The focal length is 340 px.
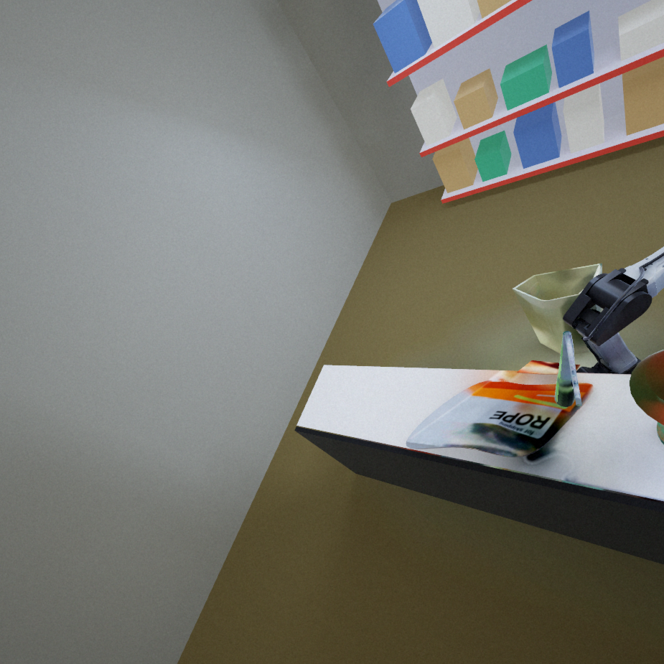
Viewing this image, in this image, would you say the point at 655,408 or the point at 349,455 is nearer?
the point at 655,408

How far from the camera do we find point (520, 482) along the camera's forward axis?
71.3cm

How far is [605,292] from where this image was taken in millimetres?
693

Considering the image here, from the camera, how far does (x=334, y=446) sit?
1.11 meters

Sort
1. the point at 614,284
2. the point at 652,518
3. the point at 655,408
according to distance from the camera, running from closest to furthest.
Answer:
the point at 655,408
the point at 652,518
the point at 614,284

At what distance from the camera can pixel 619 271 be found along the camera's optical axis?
69.5 centimetres

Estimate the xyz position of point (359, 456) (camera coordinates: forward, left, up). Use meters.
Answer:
(1.096, -0.091, -0.393)

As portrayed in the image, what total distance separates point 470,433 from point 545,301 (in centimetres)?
52.8

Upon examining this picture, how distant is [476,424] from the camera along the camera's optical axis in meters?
0.78

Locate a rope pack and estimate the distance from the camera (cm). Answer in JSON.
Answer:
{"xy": [520, 410], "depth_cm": 75.3}

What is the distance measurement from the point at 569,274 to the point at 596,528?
0.69m

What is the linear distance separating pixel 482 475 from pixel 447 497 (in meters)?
0.39

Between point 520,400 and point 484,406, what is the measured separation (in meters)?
0.08

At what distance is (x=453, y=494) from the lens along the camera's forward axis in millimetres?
1028

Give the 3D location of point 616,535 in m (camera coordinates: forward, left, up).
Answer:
(0.753, -0.617, -0.438)

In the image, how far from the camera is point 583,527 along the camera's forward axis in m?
0.80

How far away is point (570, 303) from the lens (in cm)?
101.0
